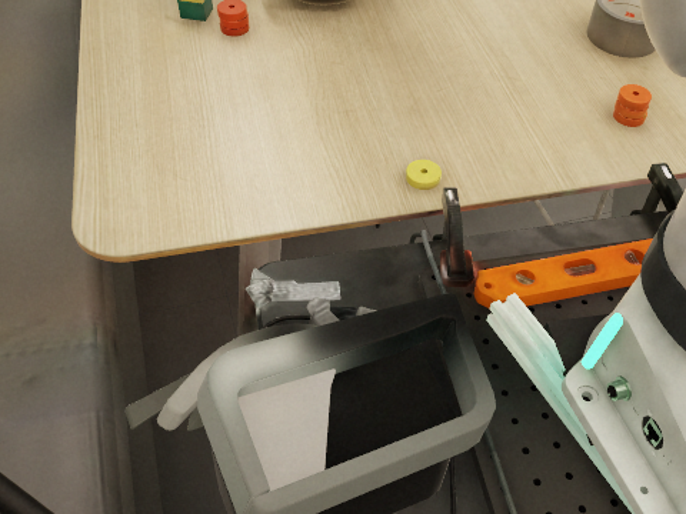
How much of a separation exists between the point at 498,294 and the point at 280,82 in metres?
0.39

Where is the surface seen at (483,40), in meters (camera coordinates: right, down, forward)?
(0.181, -0.278, 0.903)

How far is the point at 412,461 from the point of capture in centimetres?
45.8

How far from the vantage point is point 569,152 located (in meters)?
0.76

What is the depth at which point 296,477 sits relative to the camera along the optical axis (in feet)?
1.48

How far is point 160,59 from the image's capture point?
0.87 metres

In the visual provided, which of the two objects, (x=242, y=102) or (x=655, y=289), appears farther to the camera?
(x=242, y=102)

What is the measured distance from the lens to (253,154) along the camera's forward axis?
75.9 centimetres

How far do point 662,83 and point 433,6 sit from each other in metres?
0.32

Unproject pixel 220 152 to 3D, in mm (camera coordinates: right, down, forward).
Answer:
(-129, -111, 762)

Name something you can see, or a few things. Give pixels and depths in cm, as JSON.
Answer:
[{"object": "green block", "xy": [183, 6], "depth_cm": 91.3}, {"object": "yellow circle", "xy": [426, 177], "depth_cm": 72.1}, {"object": "orange circle", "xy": [638, 93], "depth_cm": 78.4}]

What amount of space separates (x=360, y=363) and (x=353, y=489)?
0.10 meters

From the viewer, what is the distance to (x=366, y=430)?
484mm

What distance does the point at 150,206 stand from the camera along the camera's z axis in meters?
0.71

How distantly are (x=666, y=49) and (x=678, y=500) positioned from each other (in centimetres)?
31.0

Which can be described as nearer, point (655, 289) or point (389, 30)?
point (655, 289)

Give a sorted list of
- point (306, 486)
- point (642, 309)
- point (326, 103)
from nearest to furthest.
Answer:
point (306, 486) < point (642, 309) < point (326, 103)

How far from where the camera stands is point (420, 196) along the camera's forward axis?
2.359 ft
